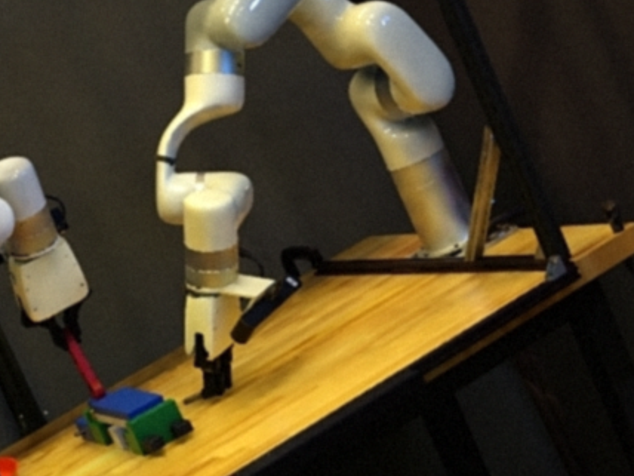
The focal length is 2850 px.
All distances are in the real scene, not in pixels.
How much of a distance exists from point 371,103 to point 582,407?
0.96m

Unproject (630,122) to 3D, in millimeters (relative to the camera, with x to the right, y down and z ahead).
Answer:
(520, -192, 4726)

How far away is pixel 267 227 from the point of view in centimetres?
492.9

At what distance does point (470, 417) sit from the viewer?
16.803 ft

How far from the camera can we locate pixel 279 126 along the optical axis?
16.210ft

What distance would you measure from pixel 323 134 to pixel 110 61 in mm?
423

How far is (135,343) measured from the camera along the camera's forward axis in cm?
480.1

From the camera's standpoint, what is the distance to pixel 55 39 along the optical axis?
15.550 feet

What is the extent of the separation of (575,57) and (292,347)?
75.5cm

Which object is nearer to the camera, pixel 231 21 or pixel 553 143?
pixel 231 21

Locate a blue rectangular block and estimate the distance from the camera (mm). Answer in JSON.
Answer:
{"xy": [108, 408], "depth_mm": 4217}

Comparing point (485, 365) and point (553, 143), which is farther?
point (553, 143)

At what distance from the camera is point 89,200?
4.76 meters

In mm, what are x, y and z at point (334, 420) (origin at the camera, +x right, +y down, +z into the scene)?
(23, 249, 3893)

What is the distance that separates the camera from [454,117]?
16.490ft

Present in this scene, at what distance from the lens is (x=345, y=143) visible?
197.06 inches

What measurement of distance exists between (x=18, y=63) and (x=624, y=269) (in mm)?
1090
